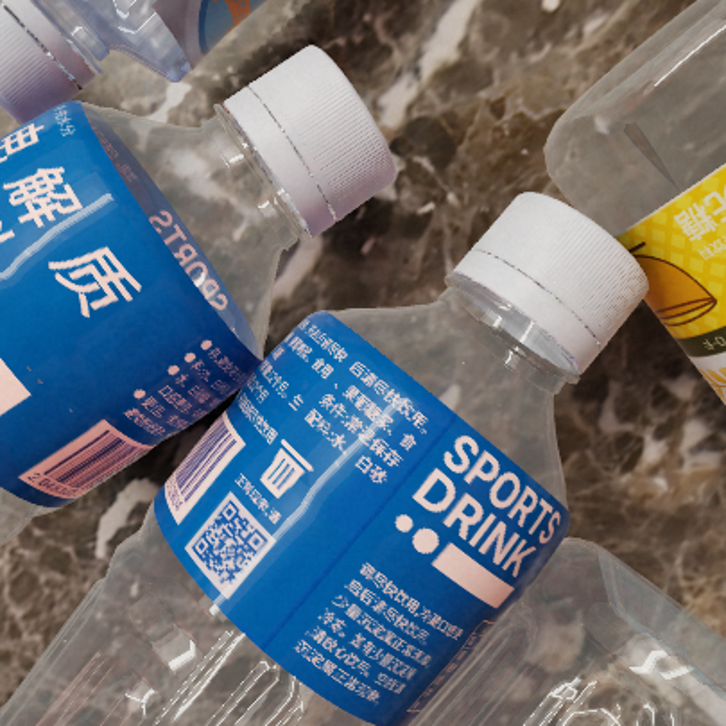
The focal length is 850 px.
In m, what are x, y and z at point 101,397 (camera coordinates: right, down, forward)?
(-0.044, 0.006, 0.138)

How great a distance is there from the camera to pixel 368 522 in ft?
0.429

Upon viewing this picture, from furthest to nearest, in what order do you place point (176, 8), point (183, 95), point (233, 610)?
point (183, 95) → point (176, 8) → point (233, 610)

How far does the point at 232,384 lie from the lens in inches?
6.10

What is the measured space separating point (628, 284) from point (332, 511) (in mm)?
66

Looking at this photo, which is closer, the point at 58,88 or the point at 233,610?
the point at 233,610

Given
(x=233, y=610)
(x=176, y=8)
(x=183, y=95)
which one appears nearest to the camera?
(x=233, y=610)

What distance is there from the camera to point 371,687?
136 millimetres

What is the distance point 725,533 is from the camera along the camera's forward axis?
0.646 ft

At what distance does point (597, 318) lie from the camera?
0.496 feet

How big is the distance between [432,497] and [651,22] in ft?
0.430

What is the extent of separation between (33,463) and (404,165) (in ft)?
0.348

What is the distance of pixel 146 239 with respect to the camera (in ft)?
0.433

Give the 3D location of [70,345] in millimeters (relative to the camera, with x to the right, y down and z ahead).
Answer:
(-47, -3, 133)

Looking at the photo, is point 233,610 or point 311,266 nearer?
point 233,610

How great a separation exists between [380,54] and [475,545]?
11.8 centimetres

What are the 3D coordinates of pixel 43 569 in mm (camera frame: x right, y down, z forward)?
(-75, 48, 194)

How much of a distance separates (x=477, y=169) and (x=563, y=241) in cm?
5.3

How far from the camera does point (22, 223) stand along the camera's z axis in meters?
0.131

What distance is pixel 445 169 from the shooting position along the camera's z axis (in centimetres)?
19.6

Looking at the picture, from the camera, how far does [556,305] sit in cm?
14.8

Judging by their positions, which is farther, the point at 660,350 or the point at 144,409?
the point at 660,350
